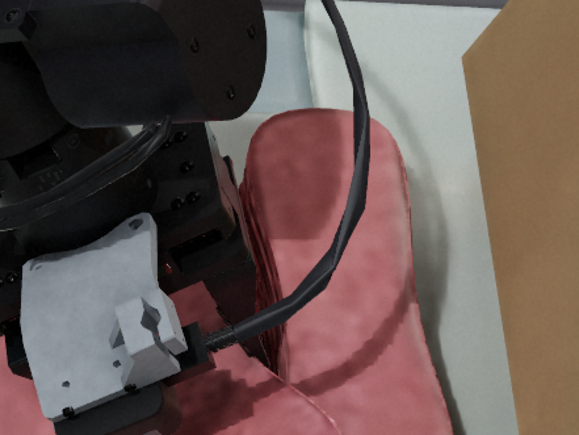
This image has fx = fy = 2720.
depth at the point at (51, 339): 96.9 cm
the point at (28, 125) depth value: 95.9 cm
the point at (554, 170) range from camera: 106.3 cm
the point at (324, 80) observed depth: 120.8 cm
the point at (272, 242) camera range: 110.2 cm
